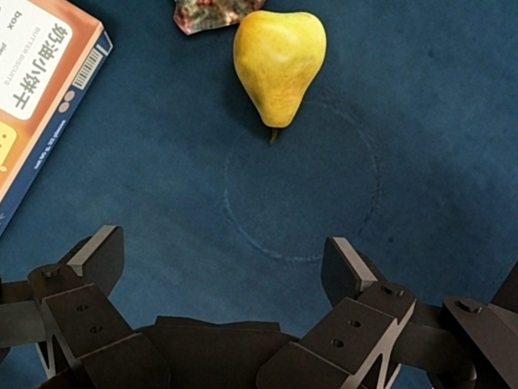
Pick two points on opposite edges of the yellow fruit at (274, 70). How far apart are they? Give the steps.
Actual size ≈ 6.9 cm
Edge pixels: (233, 48), (307, 87)
Size in the image = √((307 − 233)² + (87 − 48)²) = 84 px
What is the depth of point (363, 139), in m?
0.341
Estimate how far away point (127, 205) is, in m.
0.315
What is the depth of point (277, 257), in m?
0.334
